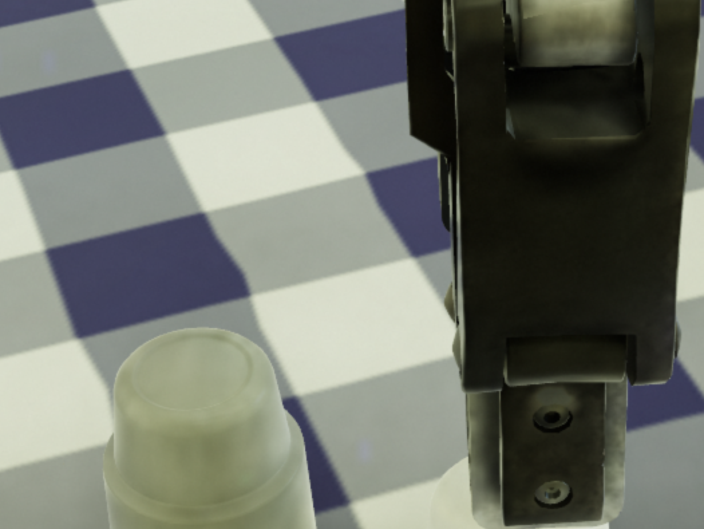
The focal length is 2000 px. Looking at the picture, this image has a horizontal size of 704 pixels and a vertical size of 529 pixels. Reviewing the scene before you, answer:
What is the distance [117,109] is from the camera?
0.572 metres

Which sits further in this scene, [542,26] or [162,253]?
[162,253]

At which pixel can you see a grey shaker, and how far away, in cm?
(190, 526), 36.3 cm

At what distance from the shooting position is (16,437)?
0.461 m

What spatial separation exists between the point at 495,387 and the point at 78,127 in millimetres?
348

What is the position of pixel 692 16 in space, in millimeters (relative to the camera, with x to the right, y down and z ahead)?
(34, -25, 199)

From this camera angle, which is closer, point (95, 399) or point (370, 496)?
point (370, 496)

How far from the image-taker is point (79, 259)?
51.5 centimetres

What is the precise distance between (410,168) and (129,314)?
0.302 feet

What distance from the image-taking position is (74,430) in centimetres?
46.1

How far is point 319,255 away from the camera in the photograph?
0.511 meters

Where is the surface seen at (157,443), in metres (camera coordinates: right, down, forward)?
(-0.035, 0.032, 0.358)

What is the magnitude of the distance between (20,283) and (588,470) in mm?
269

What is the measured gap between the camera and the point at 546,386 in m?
0.257

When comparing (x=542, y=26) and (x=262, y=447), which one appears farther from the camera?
(x=262, y=447)

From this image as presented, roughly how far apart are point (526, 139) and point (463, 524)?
0.134m

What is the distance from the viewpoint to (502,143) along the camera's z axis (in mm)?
209

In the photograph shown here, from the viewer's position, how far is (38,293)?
50.4 centimetres
